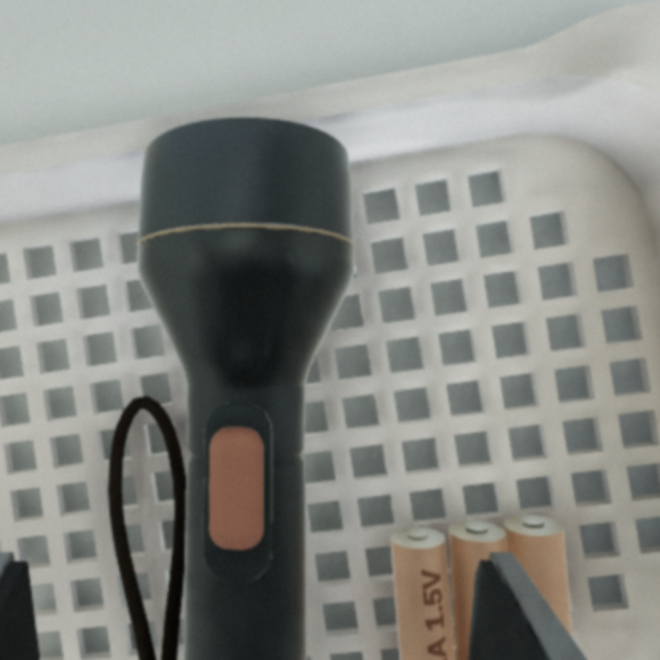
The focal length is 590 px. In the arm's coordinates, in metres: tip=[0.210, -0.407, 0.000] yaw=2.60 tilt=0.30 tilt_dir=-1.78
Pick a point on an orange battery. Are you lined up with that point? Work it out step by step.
Orange battery: pixel (428, 635)
Spot straight below the gripper: (257, 584)
Error right in the image ≈ 0.039 m
Error up in the image ≈ -0.027 m
Image right, in the arm's axes = (cos(yaw), sin(yaw)) = (cos(2.60), sin(2.60)) = (-0.857, 0.516)
Image up, in the arm's axes = (-sin(yaw), cos(yaw)) = (-0.516, -0.857)
Move = error right × image right + error up × image up = 0.039 × (-0.857, 0.516) + (-0.027) × (-0.516, -0.857) = (-0.019, 0.043) m
Target = tip + move = (0.210, -0.407) + (-0.019, 0.043) = (0.191, -0.364) m
Distance to move = √((-0.019)² + 0.043²) = 0.047 m
Lined up (within 0.02 m)? 0.047 ≥ 0.02, so no
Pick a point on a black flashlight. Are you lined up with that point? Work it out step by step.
Black flashlight: pixel (234, 328)
Spot straight below the gripper: (257, 584)
Error right in the image ≈ -0.005 m
Error up in the image ≈ 0.052 m
Image right, in the arm's axes = (cos(yaw), sin(yaw)) = (cos(2.60), sin(2.60)) = (-0.857, 0.516)
Image up, in the arm's axes = (-sin(yaw), cos(yaw)) = (-0.516, -0.857)
Move = error right × image right + error up × image up = -0.005 × (-0.857, 0.516) + 0.052 × (-0.516, -0.857) = (-0.023, -0.047) m
Target = tip + move = (0.210, -0.407) + (-0.023, -0.047) = (0.187, -0.454) m
Distance to move = √((-0.023)² + (-0.047)²) = 0.052 m
Lined up (within 0.02 m)? 0.052 ≥ 0.02, so no
